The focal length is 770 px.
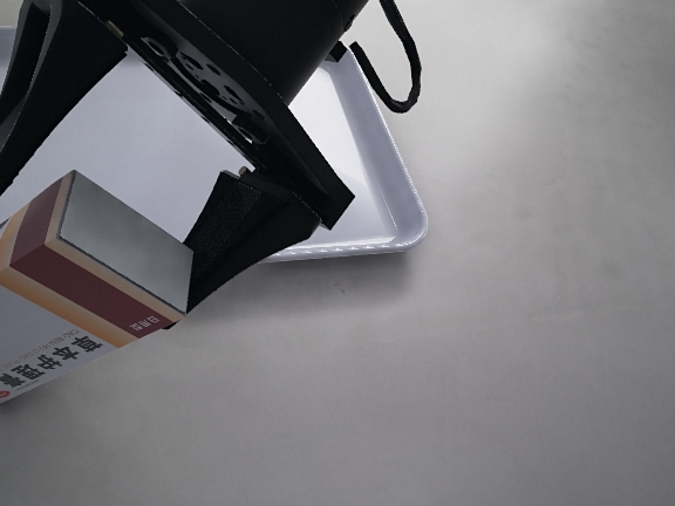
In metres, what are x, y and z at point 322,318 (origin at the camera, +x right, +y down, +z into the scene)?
(-0.008, 0.035, 0.420)

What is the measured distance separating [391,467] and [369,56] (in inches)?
12.56

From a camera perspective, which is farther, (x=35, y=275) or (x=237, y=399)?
(x=237, y=399)

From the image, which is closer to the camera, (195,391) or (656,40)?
(195,391)

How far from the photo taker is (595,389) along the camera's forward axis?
0.439 meters

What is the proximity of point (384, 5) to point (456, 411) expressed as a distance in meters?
0.206

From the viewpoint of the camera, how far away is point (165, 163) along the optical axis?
452mm

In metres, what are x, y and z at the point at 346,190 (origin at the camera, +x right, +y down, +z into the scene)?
(0.004, -0.027, 0.332)

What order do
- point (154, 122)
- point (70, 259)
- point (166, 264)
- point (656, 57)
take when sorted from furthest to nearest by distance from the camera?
1. point (656, 57)
2. point (154, 122)
3. point (166, 264)
4. point (70, 259)

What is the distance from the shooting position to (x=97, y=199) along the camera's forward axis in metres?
0.270

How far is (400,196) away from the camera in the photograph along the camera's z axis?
1.560 ft

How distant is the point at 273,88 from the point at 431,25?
38.5 cm

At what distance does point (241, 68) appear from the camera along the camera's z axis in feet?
0.859

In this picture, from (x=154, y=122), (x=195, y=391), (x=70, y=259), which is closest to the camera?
(x=70, y=259)

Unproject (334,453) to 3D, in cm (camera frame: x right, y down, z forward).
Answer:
(-0.1, 9.7, 37.3)

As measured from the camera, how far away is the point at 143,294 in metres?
0.274

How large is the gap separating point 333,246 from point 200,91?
157mm

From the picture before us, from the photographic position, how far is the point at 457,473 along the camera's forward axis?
1.259 feet

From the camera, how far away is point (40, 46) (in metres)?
0.262

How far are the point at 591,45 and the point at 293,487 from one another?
479 mm

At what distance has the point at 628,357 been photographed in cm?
45.9

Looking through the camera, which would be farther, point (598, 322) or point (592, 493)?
point (598, 322)

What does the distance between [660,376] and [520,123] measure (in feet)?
0.685
